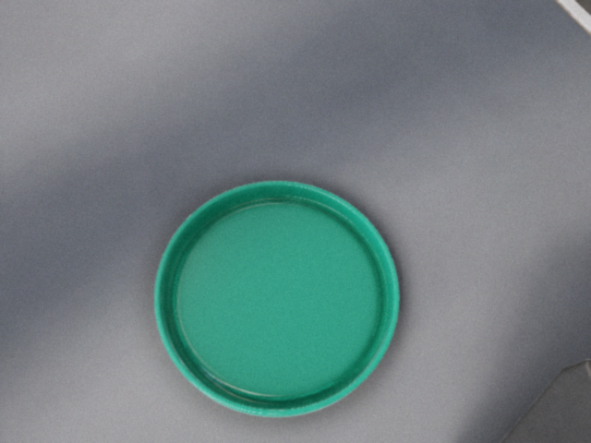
> Under 10 cm from the camera, the round green tray seen at (295, 322)?
nope
> Which object has the greater depth, point (135, 83) or point (33, 360)?
Point (135, 83), by depth.
> Depth of point (214, 166) from the viewer? Report lengths in centimetres. A rough figure will do.
I'd estimate 26 cm.
> In three-dimensional space, how far apart are point (33, 360) and point (400, 137)? Report lengths in centimetres. A rough figure will do.
approx 17 cm
> Compute the depth of point (426, 357) in camera coordinates. Report lengths in centimetres. A rough figure will do.
About 23 cm.
> what is distance of point (400, 137) to the camera
Report lengths in centimetres. A rough figure will do.
It's about 27 cm away.
